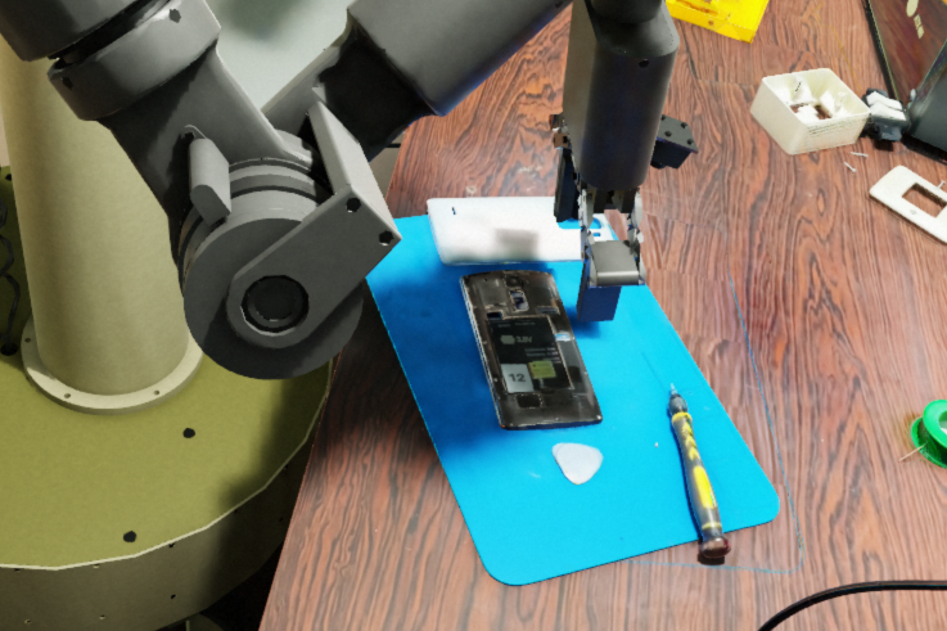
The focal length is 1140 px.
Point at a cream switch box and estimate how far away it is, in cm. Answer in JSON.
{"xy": [792, 89], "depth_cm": 102.9}
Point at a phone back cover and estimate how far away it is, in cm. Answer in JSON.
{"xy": [524, 228], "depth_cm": 86.0}
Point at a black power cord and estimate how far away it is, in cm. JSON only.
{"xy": [787, 611], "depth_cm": 55.1}
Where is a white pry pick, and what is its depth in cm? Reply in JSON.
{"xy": [580, 462], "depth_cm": 71.9}
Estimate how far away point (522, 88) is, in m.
1.00
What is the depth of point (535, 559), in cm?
66.7
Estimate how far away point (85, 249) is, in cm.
102.7
